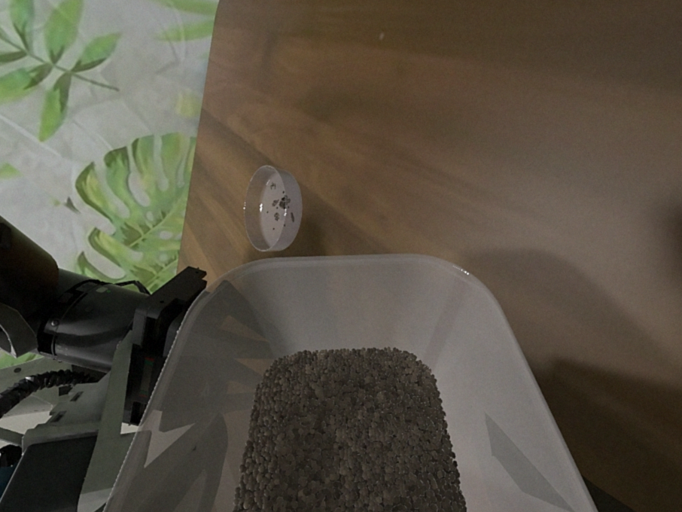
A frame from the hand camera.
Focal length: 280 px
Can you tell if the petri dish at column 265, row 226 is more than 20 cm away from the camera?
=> Yes.
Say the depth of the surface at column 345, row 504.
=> ~9.3 cm.
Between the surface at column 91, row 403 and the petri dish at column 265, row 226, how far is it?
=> ~21.3 cm.
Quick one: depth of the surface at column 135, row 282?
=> ~25.3 cm.
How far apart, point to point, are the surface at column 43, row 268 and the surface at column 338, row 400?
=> ~18.5 cm.
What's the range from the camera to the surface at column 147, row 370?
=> ~17.9 cm.
